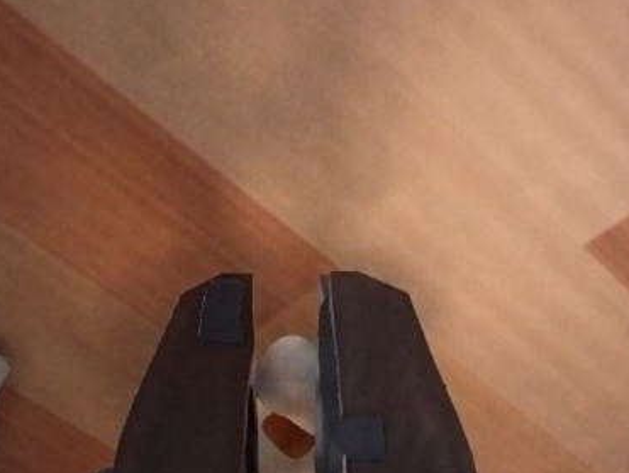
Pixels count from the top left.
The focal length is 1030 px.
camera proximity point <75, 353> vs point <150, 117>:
Point <150, 117>.
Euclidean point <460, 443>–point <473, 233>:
4.7 cm.
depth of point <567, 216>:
15.7 cm.
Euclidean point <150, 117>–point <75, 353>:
4.9 cm.
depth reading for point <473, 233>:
15.8 cm.
